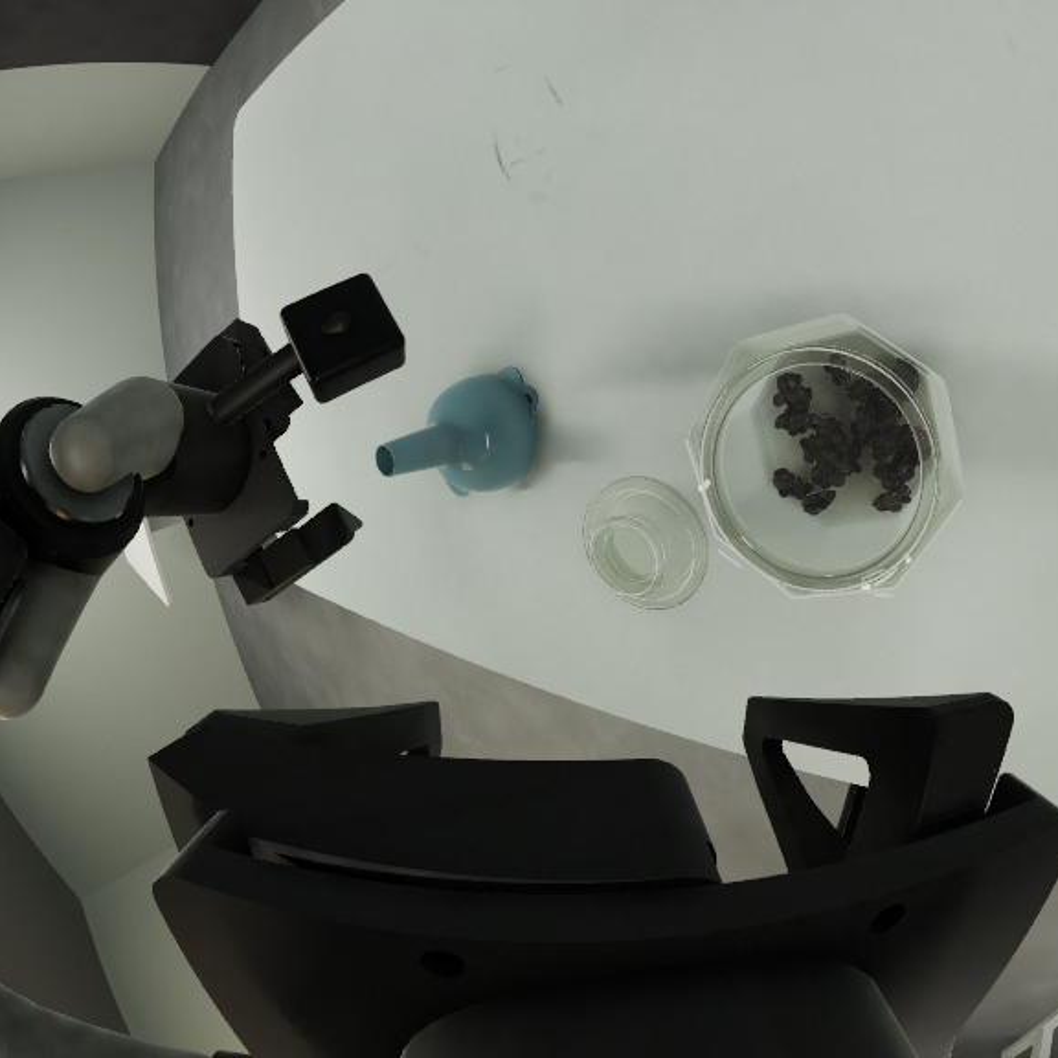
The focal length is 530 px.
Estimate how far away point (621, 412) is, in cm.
36.2
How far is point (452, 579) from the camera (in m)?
0.54
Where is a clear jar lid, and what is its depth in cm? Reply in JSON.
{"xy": [654, 540], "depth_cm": 32.5}
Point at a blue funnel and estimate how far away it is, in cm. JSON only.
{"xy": [500, 449], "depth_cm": 39.4}
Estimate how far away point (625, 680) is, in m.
0.44
